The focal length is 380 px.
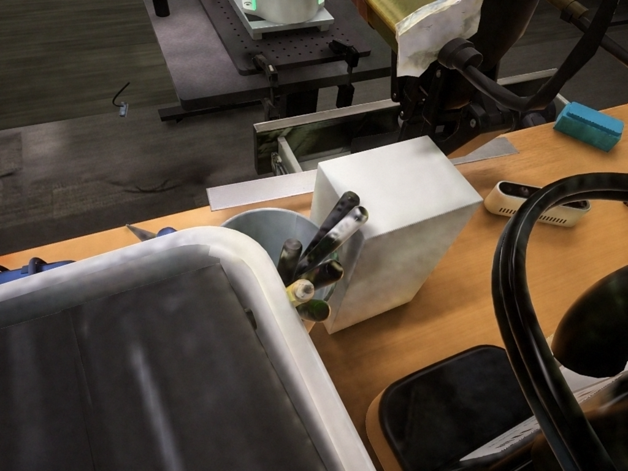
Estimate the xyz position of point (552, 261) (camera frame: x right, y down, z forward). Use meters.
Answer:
(0.211, 0.023, 0.337)

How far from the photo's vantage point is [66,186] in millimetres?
1530

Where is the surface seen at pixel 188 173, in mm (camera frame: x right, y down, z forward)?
(-538, -264, 1631)

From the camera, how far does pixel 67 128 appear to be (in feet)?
5.638

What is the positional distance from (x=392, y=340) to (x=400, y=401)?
67 mm

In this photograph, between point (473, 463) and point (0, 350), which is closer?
point (0, 350)

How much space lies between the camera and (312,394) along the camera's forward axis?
112mm

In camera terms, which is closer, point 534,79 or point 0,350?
point 0,350

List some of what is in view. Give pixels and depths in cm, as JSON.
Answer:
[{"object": "yellow cylinder", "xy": [300, 294], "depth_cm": 11.2}, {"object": "metal strip", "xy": [234, 194], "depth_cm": 31.7}, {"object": "dark pen", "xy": [334, 241], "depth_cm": 18.0}, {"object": "blue block", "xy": [599, 130], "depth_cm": 42.4}]

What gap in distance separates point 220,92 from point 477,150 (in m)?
0.520

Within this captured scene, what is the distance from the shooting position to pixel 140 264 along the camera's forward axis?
0.133m

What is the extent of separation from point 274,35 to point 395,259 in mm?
783

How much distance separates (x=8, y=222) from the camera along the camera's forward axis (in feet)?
4.628

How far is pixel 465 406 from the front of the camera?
0.217m

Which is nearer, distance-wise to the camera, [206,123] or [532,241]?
[532,241]

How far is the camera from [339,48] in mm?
800

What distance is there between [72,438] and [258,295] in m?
0.062

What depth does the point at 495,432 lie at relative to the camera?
20.9 centimetres
